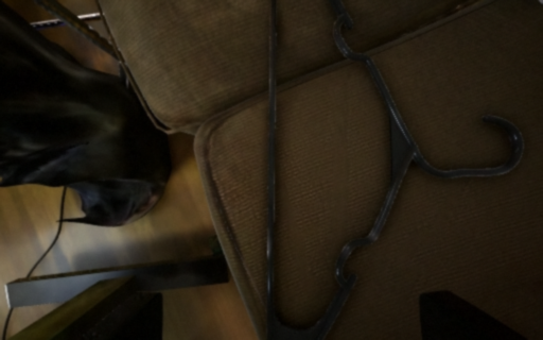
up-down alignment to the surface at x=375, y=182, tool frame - 3.9 cm up
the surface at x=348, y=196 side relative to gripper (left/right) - right
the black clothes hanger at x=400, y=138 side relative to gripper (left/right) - right
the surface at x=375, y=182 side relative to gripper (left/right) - right
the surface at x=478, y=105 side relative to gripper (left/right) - right
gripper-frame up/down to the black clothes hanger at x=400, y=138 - 7.9 cm up
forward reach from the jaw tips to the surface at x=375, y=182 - 13.1 cm
